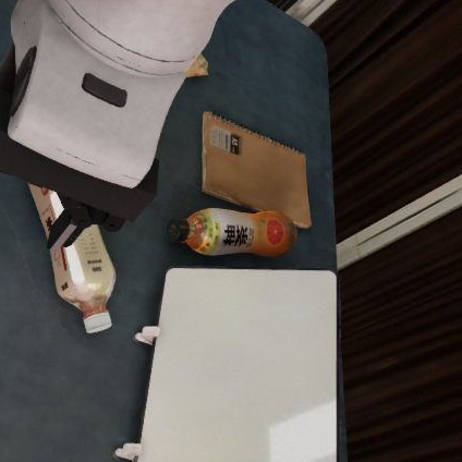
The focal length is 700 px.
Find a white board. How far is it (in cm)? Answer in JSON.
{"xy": [280, 449], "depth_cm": 77.2}
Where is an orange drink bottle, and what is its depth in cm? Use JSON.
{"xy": [233, 232], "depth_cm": 96.5}
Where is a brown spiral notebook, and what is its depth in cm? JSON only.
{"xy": [258, 160], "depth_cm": 114.1}
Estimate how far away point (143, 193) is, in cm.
34.7
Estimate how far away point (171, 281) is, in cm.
90.0
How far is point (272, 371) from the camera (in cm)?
82.3
